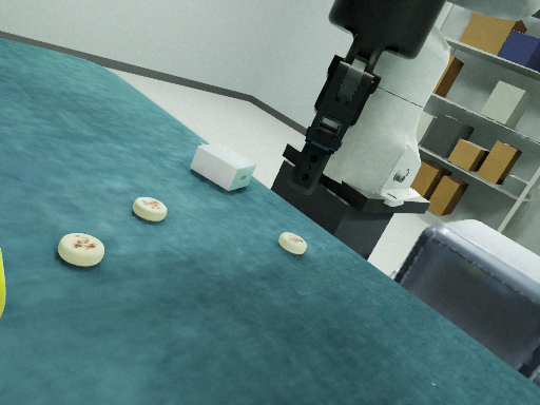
Measured across, the white charger at column 230, row 170 comes to 6.8 centimeters.
Comparing the white charger at column 230, row 170 with the small cream disc at column 92, row 253, the nearer to the camera is the small cream disc.
The real-world distance between the white charger at column 230, row 170 and the small cream disc at column 92, row 253 is approximately 22.4 centimeters.
